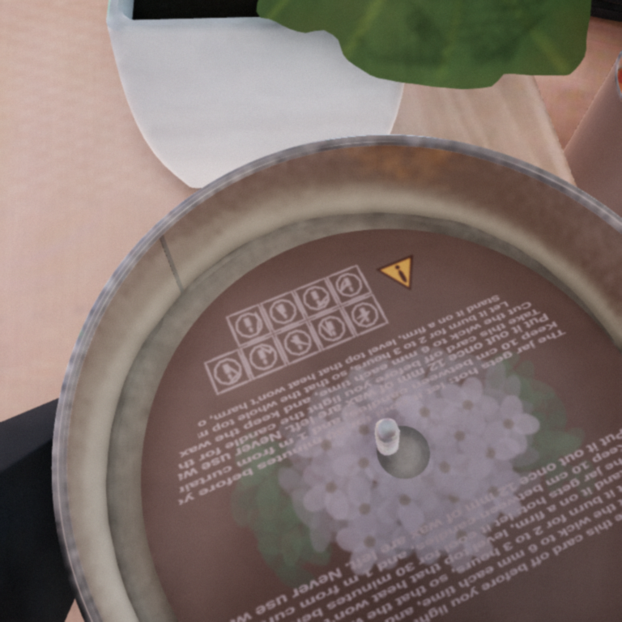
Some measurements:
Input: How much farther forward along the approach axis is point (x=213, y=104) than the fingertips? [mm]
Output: About 57 mm.
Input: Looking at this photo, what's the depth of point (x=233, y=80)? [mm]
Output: About 139 mm.
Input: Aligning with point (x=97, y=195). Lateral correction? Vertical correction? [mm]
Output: Left: 74 mm / up: 23 mm.
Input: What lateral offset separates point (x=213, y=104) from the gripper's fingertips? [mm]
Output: Left: 34 mm.
